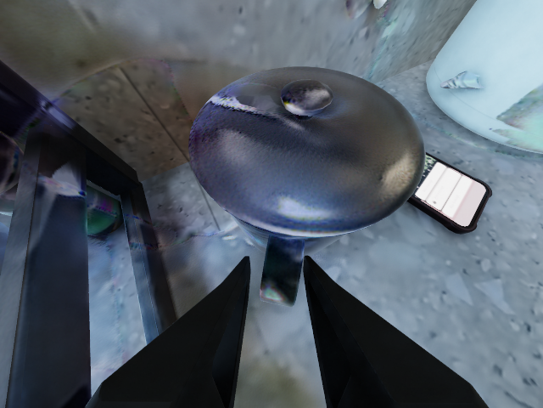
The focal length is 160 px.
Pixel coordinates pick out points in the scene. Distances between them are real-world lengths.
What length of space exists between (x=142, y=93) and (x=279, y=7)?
0.493 feet

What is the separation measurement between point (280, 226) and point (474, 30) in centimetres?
36.6

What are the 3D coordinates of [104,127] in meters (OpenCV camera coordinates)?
(-0.162, -0.074, 0.155)

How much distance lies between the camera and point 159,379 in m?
0.035

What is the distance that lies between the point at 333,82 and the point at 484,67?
258 millimetres

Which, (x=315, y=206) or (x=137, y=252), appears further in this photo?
(x=137, y=252)

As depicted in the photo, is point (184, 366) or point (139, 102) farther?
point (139, 102)

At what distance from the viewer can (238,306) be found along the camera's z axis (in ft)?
0.290

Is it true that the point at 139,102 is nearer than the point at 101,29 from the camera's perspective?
No

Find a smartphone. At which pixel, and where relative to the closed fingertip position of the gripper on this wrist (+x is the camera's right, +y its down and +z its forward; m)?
[462, 208], offset (0.216, -0.034, 0.075)

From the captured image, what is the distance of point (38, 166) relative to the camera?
9.5cm

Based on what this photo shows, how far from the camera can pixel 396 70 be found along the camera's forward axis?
304mm

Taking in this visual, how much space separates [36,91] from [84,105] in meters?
0.025

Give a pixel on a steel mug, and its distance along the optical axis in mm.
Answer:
(279, 266), 74 mm

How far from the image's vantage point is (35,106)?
0.106m

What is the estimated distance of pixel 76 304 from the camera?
0.266ft

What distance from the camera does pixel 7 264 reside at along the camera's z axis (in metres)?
0.072

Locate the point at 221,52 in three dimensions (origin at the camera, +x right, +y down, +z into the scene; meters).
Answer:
(-0.048, -0.146, 0.154)

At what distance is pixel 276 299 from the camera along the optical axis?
0.077 m
